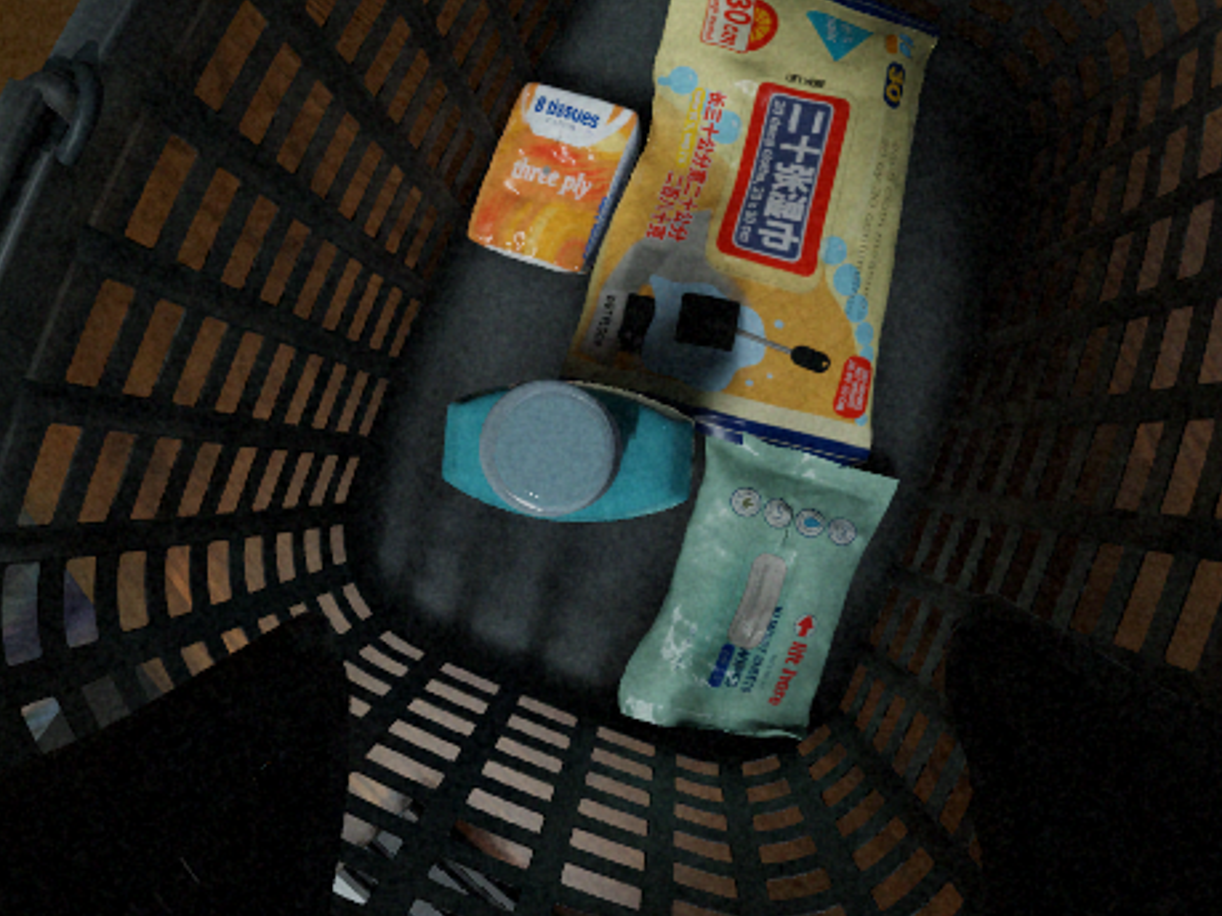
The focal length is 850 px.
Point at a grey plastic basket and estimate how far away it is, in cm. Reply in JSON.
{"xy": [533, 600], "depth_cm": 36.2}
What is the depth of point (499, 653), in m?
0.357
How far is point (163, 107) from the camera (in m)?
0.154
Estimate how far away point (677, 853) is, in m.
0.252
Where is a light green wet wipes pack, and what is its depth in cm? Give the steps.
Pixel: (778, 616)
Edges: (707, 729), (804, 452)
Apparent span = √((804 − 707)² + (729 − 452)²) = 293 px
True span ≈ 12.5 cm
Depth = focal length × true span / apparent span = 850 × 12.5 / 293 = 36.3 cm
